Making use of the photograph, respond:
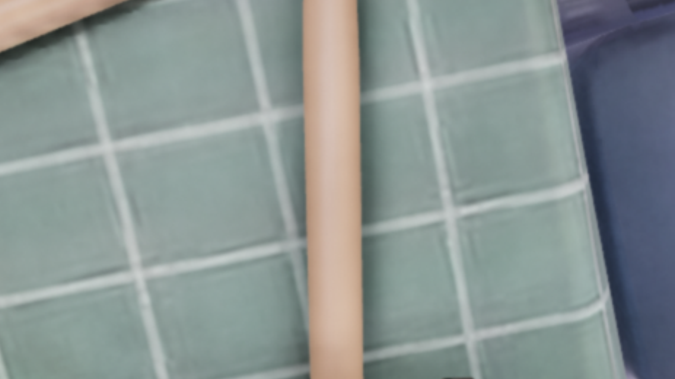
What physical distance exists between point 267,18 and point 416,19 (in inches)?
1.70

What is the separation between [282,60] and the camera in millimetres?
193

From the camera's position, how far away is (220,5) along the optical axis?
0.629 ft

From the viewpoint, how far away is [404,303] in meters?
0.199

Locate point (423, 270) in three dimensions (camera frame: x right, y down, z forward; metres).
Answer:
(0.026, 0.025, 0.198)

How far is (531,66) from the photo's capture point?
0.192 metres

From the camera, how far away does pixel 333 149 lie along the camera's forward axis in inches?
7.03

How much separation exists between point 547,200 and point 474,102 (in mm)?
37

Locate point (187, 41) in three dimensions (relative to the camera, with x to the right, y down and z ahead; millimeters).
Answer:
(-43, -43, 193)

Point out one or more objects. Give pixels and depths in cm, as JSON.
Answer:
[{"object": "wooden drumstick", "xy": [324, 153], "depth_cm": 17.9}]

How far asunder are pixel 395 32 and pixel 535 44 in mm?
41

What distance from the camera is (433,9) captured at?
191 millimetres

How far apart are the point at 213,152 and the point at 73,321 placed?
6.8 centimetres

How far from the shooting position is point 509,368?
200 millimetres

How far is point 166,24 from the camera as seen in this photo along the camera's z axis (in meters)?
0.193
